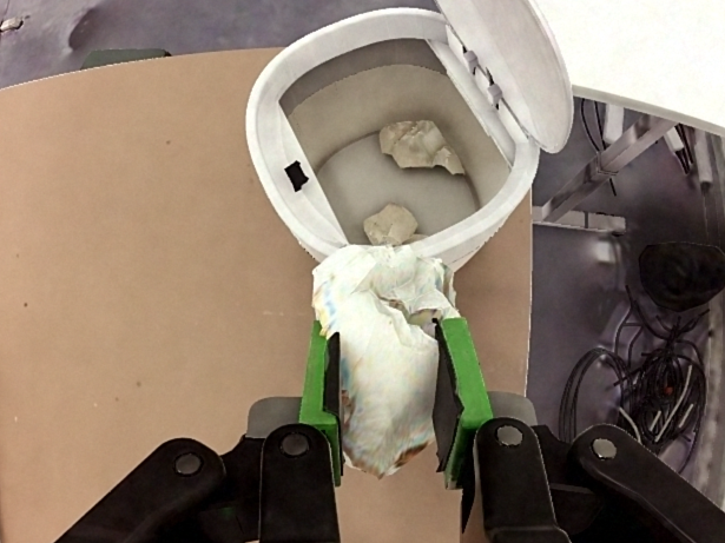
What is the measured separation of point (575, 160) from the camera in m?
1.248

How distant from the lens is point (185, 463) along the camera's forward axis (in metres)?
0.067

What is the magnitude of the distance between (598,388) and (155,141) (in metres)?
1.252

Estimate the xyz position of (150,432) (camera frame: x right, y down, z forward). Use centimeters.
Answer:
(-17.2, 13.2, 31.8)

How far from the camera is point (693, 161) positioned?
1.220 meters

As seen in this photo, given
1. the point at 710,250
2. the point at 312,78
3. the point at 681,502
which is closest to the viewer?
the point at 681,502

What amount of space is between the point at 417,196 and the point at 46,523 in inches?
18.23

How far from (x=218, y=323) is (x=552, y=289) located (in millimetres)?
1083

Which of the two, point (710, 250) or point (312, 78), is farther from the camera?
point (710, 250)

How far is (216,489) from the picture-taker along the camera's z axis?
66 mm

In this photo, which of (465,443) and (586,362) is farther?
(586,362)

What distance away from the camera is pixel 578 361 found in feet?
3.788

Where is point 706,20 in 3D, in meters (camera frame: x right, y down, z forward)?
(0.400, -0.289, 0.349)

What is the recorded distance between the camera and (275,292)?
32.9cm

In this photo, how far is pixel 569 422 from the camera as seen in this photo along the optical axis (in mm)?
1101

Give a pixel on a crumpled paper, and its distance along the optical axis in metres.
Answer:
(382, 402), 0.103 metres

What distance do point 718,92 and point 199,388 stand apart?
56.9 cm

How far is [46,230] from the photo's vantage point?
0.354 metres
